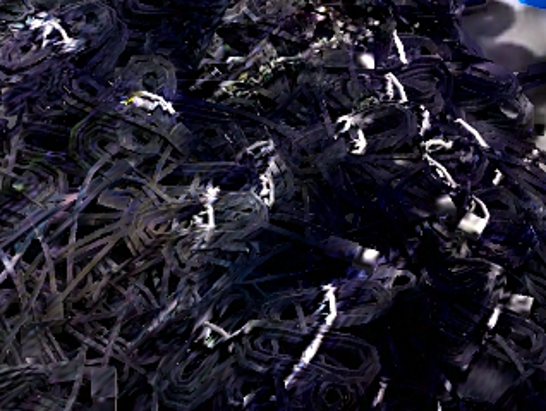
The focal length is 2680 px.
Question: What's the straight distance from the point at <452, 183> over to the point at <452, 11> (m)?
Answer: 0.18 meters

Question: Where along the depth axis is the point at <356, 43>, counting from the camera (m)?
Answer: 1.50 meters

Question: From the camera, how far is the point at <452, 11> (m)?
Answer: 1.59 meters

